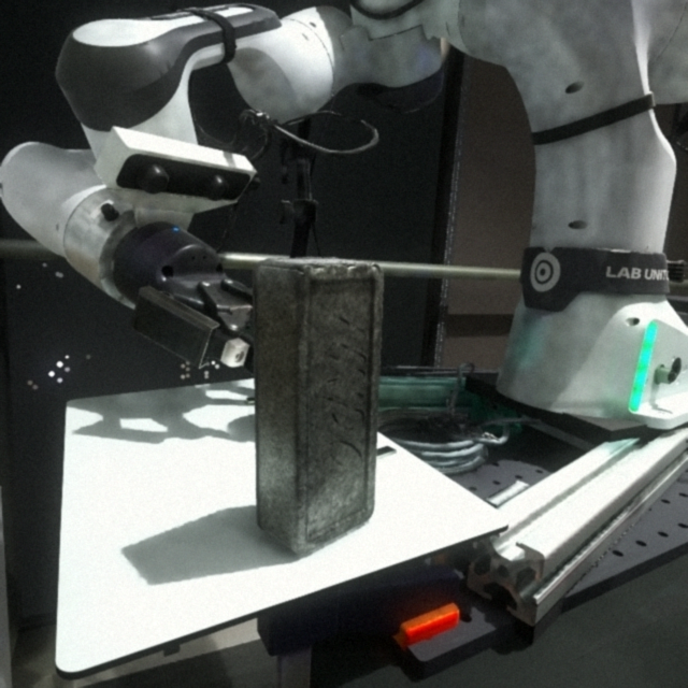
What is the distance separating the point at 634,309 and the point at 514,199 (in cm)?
122.2

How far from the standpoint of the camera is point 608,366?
1.349 feet

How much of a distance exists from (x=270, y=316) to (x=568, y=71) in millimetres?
334

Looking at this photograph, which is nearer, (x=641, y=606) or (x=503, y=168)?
(x=641, y=606)

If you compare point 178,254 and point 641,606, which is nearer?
point 641,606

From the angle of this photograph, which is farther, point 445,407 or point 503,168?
point 503,168

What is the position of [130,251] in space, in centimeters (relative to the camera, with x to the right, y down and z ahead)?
(-16.5, -7.2, 38.1)

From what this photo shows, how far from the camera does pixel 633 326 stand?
404mm

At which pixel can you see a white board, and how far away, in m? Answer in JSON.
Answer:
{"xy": [186, 535], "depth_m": 0.230}

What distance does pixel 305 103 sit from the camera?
60.2 centimetres

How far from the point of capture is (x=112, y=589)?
0.194 meters

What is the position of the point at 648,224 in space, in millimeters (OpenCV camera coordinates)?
(248, -98, 402)

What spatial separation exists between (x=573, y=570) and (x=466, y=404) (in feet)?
0.944

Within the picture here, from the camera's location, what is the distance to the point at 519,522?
0.266 m

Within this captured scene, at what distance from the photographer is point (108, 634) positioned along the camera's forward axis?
0.172 meters

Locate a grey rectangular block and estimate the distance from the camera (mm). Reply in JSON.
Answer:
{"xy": [311, 323], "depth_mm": 198}

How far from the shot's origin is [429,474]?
0.296 m

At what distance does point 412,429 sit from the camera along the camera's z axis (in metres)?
0.500

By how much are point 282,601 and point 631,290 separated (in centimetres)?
36.6
